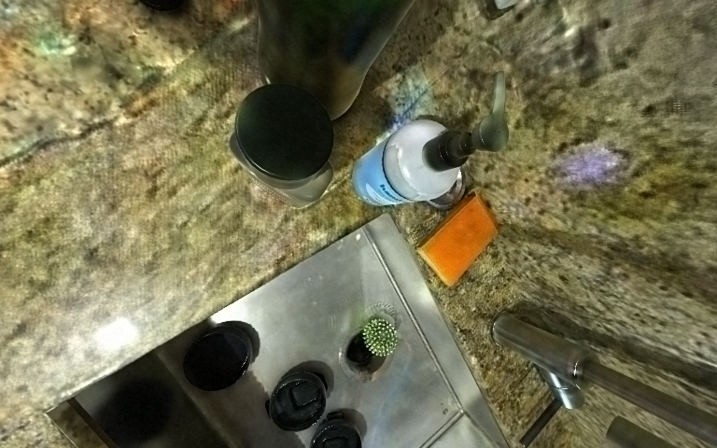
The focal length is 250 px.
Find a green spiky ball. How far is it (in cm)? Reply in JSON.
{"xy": [382, 329], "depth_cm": 47.2}
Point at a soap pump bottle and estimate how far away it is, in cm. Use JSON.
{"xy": [397, 165], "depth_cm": 19.2}
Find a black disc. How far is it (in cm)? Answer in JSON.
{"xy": [298, 413], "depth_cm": 43.3}
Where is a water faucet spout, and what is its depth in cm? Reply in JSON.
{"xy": [682, 419], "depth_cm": 20.6}
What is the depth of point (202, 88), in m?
0.251
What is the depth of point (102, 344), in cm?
23.1
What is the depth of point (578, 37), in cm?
18.8
